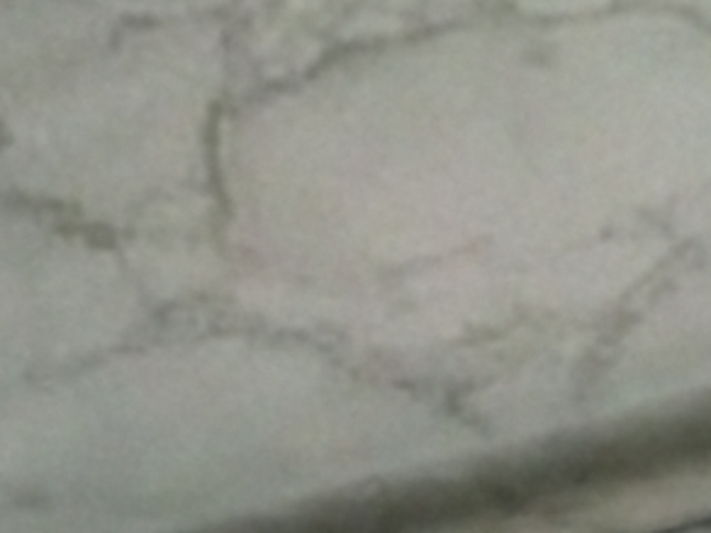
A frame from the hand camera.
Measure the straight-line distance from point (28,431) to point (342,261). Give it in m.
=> 0.091 metres
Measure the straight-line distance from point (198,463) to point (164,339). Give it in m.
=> 0.040 metres
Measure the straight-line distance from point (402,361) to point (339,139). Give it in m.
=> 0.064 metres
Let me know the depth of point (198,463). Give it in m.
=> 0.452 metres
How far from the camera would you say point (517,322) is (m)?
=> 0.427 metres
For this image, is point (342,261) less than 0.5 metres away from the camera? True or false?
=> true
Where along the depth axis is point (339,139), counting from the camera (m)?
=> 0.395 metres
